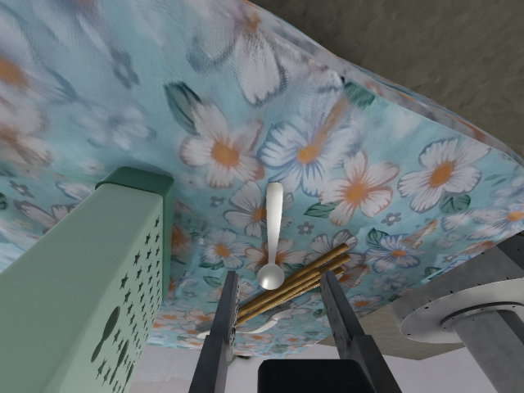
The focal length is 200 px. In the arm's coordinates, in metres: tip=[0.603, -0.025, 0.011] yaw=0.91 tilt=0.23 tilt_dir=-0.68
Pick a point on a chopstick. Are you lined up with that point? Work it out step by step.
Chopstick: pixel (272, 304)
Where the gripper would land: (274, 201)
Error right in the image ≈ 0.004 m
Error up in the image ≈ -0.182 m
Image right, in the arm's axes = (cos(yaw), sin(yaw)) = (cos(0.91), sin(0.91)) = (0.614, 0.790)
Image up, in the arm's axes = (-sin(yaw), cos(yaw)) = (-0.790, 0.614)
Move = error right * image right + error up * image up = 0.004 * (0.614, 0.790) + (-0.182) * (-0.790, 0.614) = (0.146, -0.109) m
New position = tip + move = (0.603, -0.025) + (0.146, -0.109) = (0.749, -0.134) m
Length of the move = sqrt(0.146^2 + (-0.109)^2) = 0.182 m
Lined up (within 0.02 m)? 0.182 >= 0.02, so no
